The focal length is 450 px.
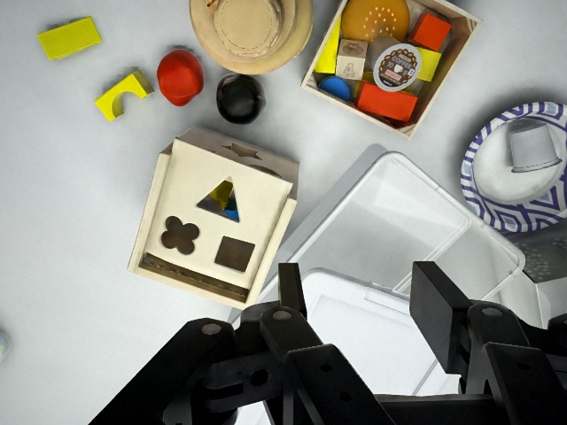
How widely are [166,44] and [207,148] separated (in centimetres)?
14.3

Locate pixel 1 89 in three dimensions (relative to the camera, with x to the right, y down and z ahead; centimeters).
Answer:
(-35.3, -15.4, 55.3)

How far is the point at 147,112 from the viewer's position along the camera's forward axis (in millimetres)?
555

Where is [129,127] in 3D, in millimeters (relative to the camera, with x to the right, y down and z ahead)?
(-193, -107, 562)

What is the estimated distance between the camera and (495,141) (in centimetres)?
54.6

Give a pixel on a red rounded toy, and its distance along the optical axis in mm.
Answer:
(184, 85), 498 mm

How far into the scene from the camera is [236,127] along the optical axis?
556 mm

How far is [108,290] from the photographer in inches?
25.58

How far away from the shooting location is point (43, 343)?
27.19 inches

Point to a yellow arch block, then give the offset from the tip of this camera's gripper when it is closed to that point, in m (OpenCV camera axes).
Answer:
(112, 103), offset (-0.226, -0.154, 0.353)

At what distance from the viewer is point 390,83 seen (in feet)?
1.567

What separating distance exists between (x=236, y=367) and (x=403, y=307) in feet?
1.323

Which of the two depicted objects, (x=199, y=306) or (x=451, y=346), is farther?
(x=199, y=306)

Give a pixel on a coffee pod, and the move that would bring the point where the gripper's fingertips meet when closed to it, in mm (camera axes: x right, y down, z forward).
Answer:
(382,52), offset (72, -185, 286)

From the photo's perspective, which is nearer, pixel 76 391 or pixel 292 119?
pixel 292 119

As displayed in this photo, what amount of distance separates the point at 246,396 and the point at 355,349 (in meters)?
0.422

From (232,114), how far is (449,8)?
239mm

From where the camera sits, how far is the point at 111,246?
62.4cm

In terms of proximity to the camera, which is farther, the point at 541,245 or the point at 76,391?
the point at 76,391

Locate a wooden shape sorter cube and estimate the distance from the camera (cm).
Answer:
[236, 274], 48.1 cm

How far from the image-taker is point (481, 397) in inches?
3.77
